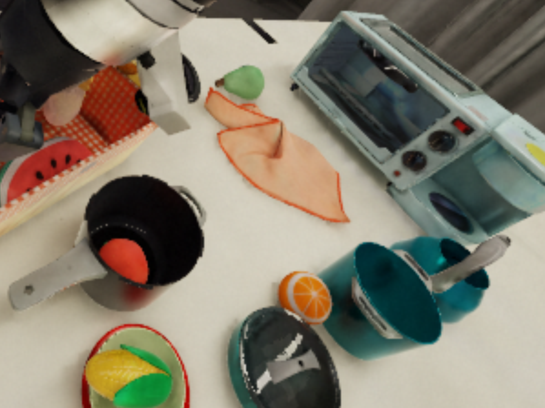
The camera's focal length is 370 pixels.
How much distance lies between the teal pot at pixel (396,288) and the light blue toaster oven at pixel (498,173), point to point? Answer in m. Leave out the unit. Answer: 0.279
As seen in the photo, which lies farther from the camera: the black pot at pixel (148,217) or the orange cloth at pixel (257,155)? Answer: orange cloth
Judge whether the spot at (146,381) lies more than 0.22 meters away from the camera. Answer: yes
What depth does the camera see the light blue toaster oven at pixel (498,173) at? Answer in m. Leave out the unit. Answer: 0.722
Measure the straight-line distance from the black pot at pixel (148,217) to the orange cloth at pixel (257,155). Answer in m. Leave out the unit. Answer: 0.246
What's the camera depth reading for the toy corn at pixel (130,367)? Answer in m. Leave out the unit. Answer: 0.304
